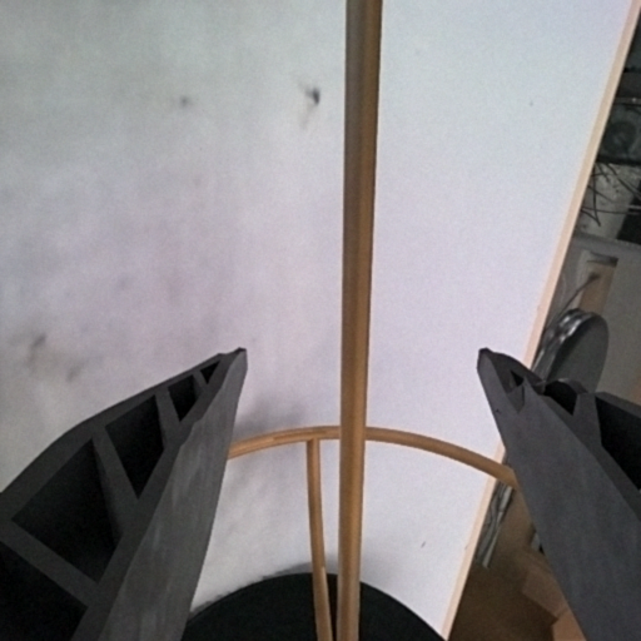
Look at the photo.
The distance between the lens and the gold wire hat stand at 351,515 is 12.2 cm.
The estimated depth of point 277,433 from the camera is 21.1 cm.
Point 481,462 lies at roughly 19.7 cm from the camera.
